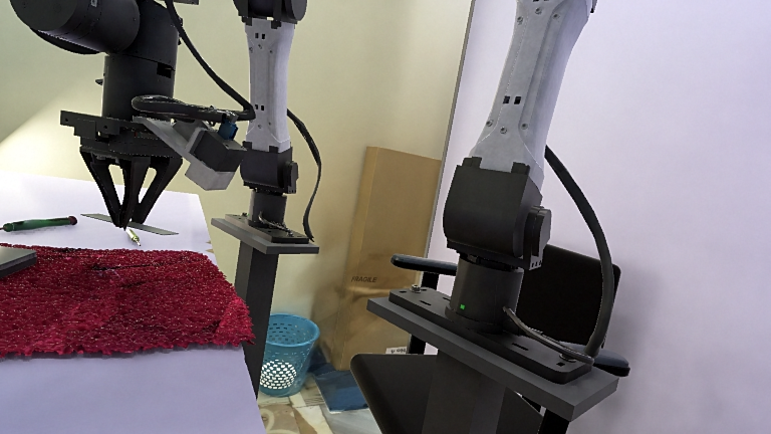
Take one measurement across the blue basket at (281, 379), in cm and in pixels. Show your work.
Real span ≈ 34.5 cm
Edge pixels: (284, 393), (296, 315)
Apparent span = √((296 - 284)² + (393 - 315)²) = 79 px
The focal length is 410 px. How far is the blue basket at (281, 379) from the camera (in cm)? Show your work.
Depth = focal length × real span / apparent span = 410 × 34.5 / 79 = 179.1 cm
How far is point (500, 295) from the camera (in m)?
0.375
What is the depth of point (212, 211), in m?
1.691
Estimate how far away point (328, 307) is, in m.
2.132
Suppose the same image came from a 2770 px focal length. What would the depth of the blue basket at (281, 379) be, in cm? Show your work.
Depth = focal length × real span / apparent span = 2770 × 34.5 / 79 = 1209.7 cm
